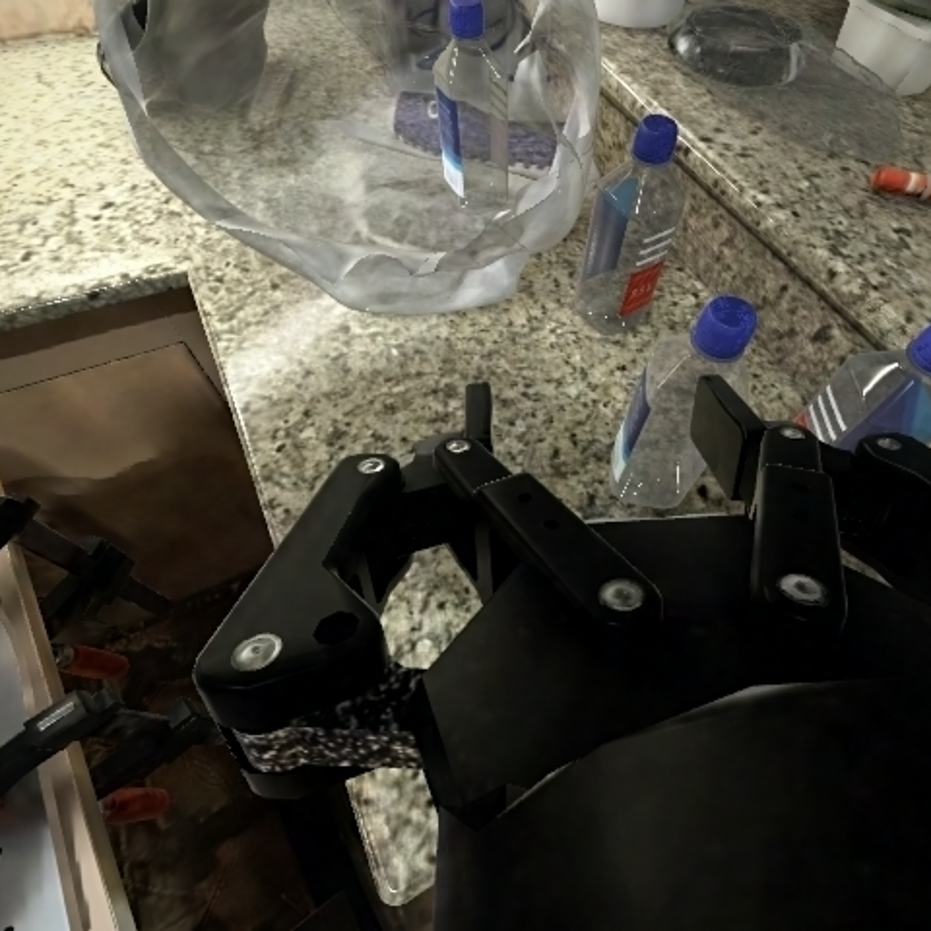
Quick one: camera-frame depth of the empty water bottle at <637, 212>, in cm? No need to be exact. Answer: Roughly 40cm.
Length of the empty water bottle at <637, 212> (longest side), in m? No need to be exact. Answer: Roughly 0.15m at its longest.
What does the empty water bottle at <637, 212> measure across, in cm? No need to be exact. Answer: I'd say 7cm.
